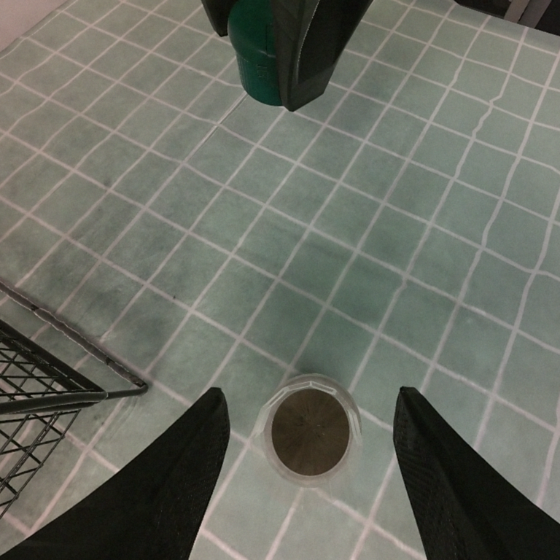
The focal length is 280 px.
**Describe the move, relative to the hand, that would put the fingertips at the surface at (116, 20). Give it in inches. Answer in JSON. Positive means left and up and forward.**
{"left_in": 8.3, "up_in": 9.3, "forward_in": 11.2}

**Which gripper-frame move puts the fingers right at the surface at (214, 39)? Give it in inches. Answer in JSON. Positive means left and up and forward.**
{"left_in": 4.1, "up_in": 8.3, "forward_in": 10.5}

